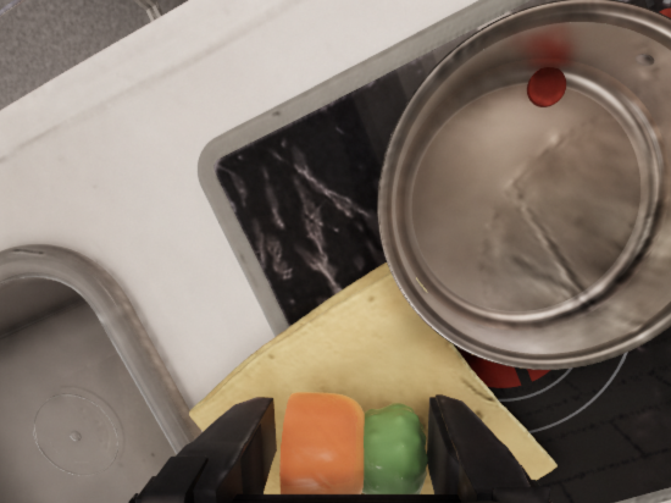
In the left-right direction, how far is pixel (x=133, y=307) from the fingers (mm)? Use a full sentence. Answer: For the fingers to line up with pixel (x=133, y=307), the hand should shift 88 mm left.
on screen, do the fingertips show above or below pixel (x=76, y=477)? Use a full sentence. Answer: The fingertips appear above pixel (x=76, y=477) in the 2D image.
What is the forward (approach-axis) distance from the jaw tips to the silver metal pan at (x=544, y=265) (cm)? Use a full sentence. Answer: The approach depth from the fingertips to the silver metal pan at (x=544, y=265) is about 1.7 cm.
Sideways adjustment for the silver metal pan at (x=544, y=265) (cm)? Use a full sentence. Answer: Centering the tool tip on the silver metal pan at (x=544, y=265) calls for a sideways translation of 6.9 cm right.
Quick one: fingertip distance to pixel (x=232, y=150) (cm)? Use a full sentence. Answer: Pixel (x=232, y=150) lies roughly 10.4 cm from the fingertips.
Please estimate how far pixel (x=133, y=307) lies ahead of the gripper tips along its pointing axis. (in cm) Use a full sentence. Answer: Depth-wise, along the approach, pixel (x=133, y=307) lies in front of the fingers by 3.5 cm.
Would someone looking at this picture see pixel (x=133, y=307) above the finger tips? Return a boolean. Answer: True.
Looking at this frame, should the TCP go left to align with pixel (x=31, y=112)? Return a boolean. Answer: True
